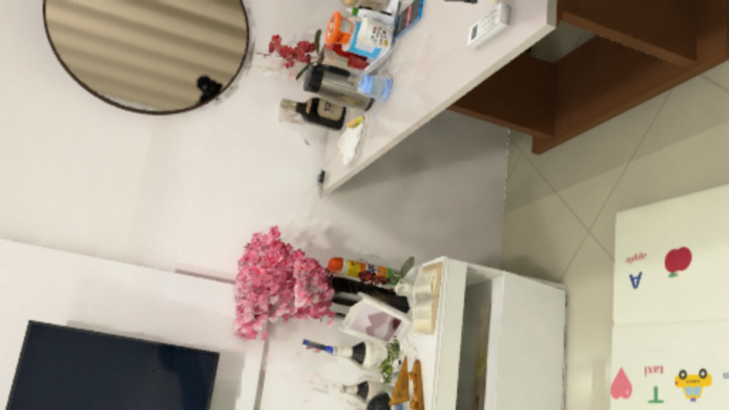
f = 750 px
- What is the distance between the blue cased smartphone at (412, 17) and the white remote at (496, 26), measured point to point, in m? Tell me briefly.
- Around 0.59 metres, point to point.
- How far is the spot at pixel (13, 177) located from the spot at pixel (126, 232), in m? Tell me briefly.
- Somewhere around 0.38 metres.
- Checking: how far is the white remote at (496, 26) from my camera right now, in m? Tell me briefly.
- Depth: 1.67 metres.
- How far does the camera sit from the blue cased smartphone at (412, 17), in m? Answer in a sentence.
- The depth is 2.22 metres.
- depth check: the spot at pixel (126, 232) vs the spot at pixel (510, 43), which is farther
Answer in a sentence.
- The spot at pixel (126, 232) is more distant.
- Guess how far the spot at pixel (13, 177) is from the lens. In m, please. Tell me briefly.
- Maybe 2.34 metres.
